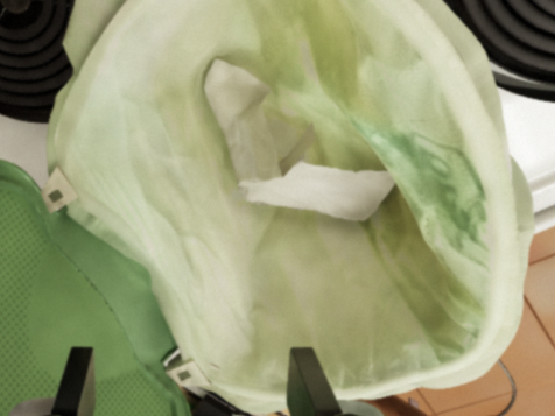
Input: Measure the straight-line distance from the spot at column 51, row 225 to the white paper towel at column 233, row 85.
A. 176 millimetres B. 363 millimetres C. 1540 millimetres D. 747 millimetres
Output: A
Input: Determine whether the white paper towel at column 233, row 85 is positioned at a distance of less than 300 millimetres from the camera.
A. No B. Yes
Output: A
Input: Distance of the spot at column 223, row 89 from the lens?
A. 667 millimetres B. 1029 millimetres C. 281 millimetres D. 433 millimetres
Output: D
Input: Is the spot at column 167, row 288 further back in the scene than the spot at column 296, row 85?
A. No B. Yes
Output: A
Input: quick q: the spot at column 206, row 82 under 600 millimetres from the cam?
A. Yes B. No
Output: A
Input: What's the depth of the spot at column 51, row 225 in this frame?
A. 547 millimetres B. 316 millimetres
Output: B
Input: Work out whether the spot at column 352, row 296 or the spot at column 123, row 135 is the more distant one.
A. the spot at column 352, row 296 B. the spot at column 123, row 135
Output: A
